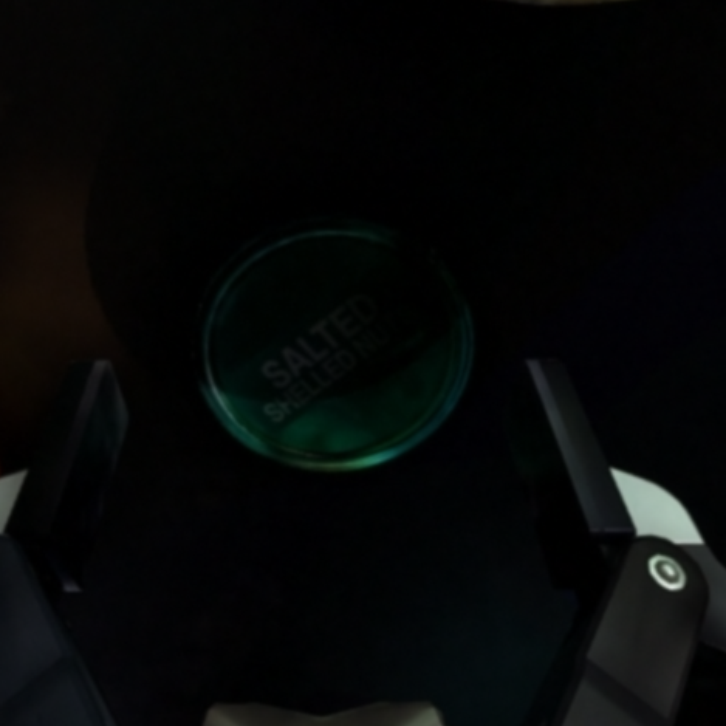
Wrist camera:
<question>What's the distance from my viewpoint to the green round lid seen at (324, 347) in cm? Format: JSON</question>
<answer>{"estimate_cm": 18.0}</answer>
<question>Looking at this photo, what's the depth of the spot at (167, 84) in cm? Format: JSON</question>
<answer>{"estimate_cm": 14.3}</answer>
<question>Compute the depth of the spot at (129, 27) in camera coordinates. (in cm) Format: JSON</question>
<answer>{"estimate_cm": 13.5}</answer>
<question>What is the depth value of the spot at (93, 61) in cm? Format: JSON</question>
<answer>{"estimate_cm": 13.8}</answer>
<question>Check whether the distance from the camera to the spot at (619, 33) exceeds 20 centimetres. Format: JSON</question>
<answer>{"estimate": false}</answer>
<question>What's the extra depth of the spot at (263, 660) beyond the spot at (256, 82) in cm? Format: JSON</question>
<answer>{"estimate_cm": 10.7}</answer>
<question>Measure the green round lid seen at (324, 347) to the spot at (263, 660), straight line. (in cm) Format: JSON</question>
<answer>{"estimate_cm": 14.6}</answer>
